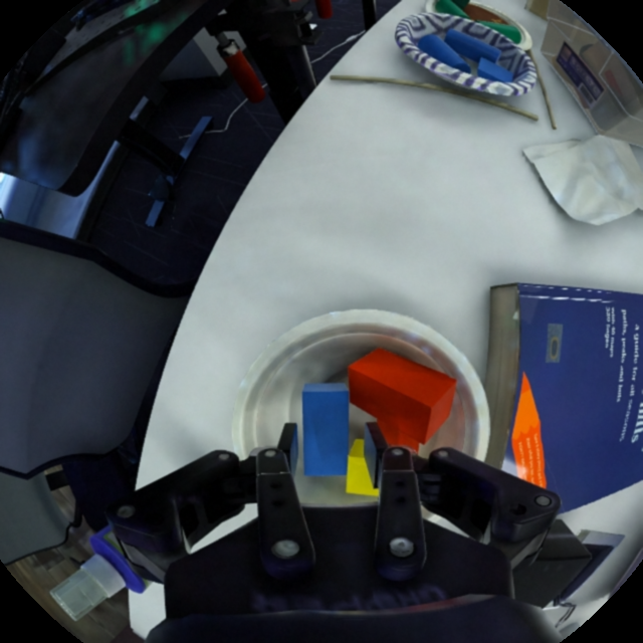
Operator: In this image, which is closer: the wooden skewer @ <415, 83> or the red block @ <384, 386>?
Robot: The red block sits closer.
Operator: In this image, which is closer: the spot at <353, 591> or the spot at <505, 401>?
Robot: The spot at <353, 591> sits closer.
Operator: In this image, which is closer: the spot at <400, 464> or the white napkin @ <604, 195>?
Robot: The spot at <400, 464> sits closer.
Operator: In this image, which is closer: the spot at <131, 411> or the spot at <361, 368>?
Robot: The spot at <361, 368> sits closer.
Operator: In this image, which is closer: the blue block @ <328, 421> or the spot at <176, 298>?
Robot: The blue block @ <328, 421> sits closer.
